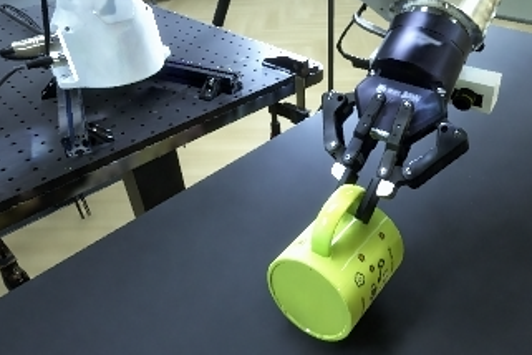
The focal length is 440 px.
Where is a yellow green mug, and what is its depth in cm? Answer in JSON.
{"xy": [304, 277], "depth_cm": 35.1}
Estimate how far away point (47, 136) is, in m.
0.630
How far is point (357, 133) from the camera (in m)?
0.374
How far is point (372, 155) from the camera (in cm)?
61.5
